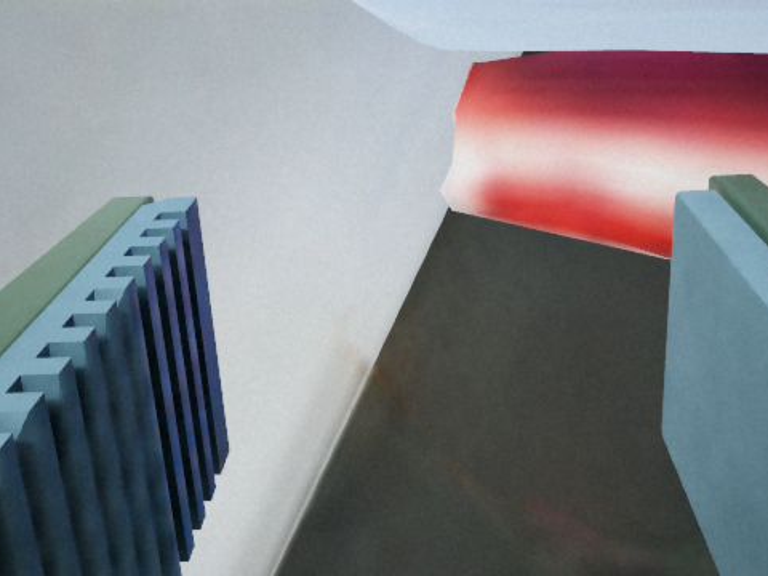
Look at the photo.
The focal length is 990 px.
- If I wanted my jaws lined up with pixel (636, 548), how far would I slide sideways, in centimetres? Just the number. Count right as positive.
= 4
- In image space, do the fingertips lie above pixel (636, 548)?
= yes
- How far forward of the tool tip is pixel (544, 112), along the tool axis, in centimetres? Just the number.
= 4
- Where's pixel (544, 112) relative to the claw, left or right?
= right
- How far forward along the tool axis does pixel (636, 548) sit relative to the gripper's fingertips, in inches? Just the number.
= 3
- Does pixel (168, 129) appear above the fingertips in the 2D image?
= yes
